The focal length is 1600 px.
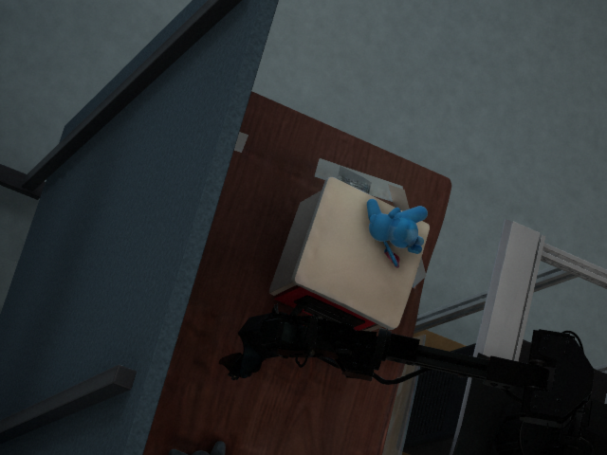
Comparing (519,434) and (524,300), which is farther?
(524,300)

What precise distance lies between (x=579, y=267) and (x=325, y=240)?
473 mm

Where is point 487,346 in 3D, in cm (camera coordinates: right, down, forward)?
(24.9, 16.1, 216.8)

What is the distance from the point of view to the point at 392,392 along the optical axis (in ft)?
6.885

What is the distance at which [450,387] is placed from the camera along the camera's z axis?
8.498 ft

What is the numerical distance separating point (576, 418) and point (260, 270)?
0.447 m

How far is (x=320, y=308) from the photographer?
202.6 cm

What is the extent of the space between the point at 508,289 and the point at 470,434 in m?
0.213

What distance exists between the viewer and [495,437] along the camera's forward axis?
6.969ft

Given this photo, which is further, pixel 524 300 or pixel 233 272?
pixel 524 300

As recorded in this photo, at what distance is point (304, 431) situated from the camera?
6.674 feet

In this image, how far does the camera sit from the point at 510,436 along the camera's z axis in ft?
6.810

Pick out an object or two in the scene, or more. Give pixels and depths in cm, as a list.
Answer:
- blue plush toy (401, 222): 198.8 cm

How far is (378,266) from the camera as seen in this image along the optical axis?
2.014 meters

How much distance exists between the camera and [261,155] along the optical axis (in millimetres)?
2096

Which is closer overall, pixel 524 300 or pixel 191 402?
pixel 191 402

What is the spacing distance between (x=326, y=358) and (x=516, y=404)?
302 millimetres

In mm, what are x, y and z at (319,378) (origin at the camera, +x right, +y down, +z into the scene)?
(20, 194, 2059)
